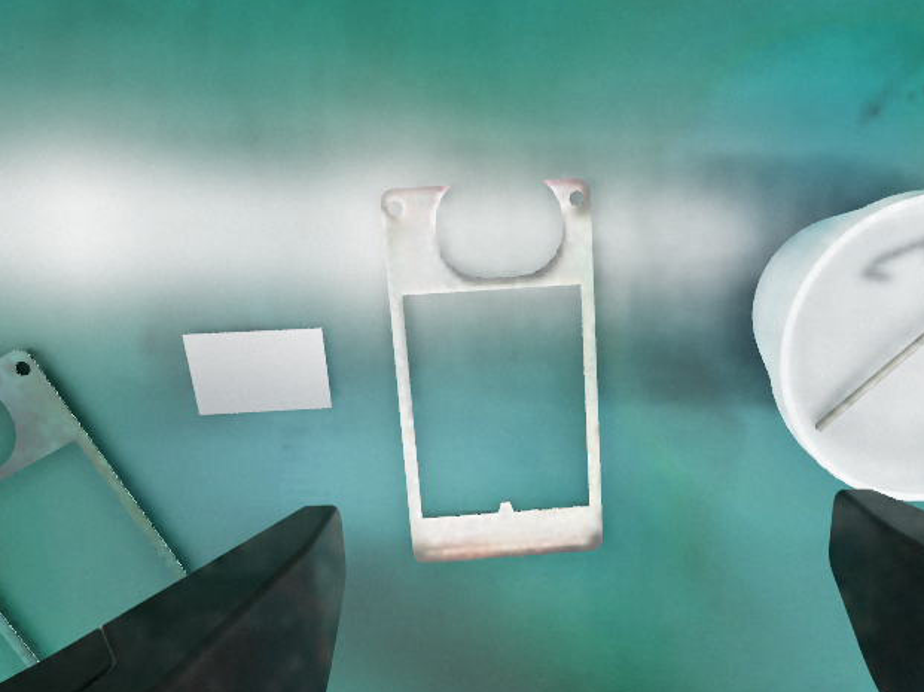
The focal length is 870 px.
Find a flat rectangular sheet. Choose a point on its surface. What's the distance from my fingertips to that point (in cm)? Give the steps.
Where the fingertips would meet: pixel (588, 538), depth ≈ 10.8 cm
Flat rectangular sheet: pixel (256, 359), depth ≈ 21.2 cm
Ahead = object depth - fingertip depth = 21.2 - 10.8 = 10.4 cm
Right of the fingertips ≈ -7.4 cm
Down from the fingertips ≈ -2.1 cm
Total distance = sqrt(ahead^2 + right^2 + down^2) = sqrt(10.4^2 + (-7.4)^2 + (-2.1)^2) = 12.9 cm
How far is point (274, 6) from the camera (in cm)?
19.6
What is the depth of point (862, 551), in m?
0.097
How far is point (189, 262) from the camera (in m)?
0.208
